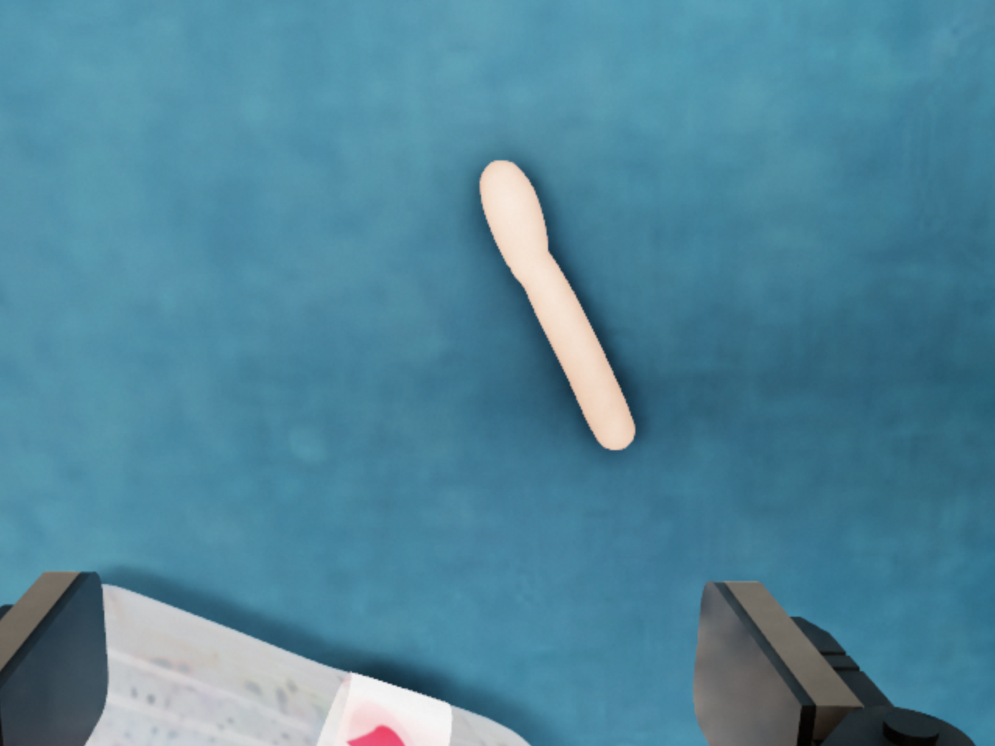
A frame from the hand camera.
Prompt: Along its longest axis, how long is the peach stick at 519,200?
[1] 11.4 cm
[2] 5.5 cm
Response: 2

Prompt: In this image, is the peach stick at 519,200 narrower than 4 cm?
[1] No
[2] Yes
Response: 2

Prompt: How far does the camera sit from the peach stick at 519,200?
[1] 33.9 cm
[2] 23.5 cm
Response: 1

